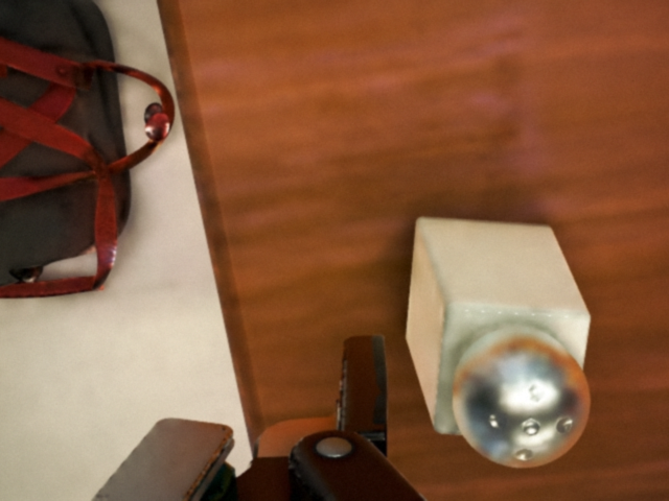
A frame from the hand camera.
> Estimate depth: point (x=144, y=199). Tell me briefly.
Approximately 102.1 centimeters.
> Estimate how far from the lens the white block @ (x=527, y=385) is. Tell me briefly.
That's 16.0 centimeters.
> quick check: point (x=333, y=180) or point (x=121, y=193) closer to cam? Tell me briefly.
Looks like point (x=333, y=180).
